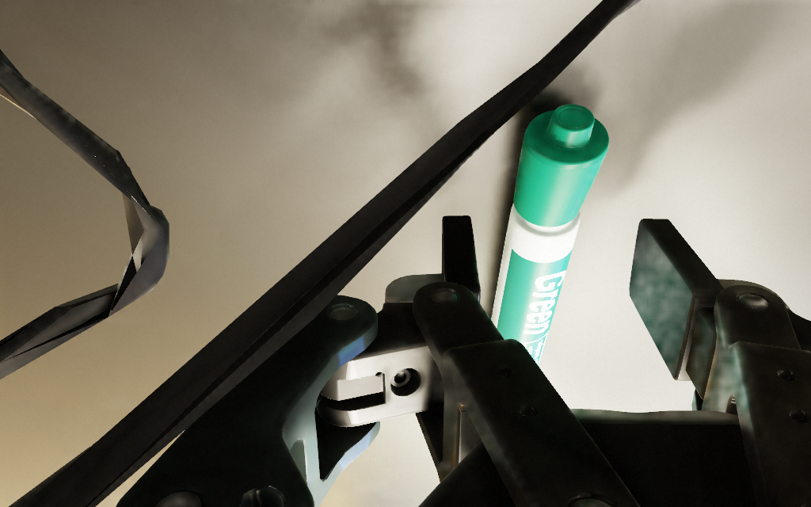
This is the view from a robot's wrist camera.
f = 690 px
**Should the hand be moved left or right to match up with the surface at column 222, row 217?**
left

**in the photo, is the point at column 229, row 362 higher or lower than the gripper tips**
lower

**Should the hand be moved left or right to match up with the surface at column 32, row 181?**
left

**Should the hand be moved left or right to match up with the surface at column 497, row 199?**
left

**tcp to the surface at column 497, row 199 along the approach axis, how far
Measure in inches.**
0.6

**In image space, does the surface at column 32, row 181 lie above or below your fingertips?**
above

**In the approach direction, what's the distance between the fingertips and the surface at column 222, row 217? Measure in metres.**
0.019

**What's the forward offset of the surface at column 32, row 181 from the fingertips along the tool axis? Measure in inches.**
0.5

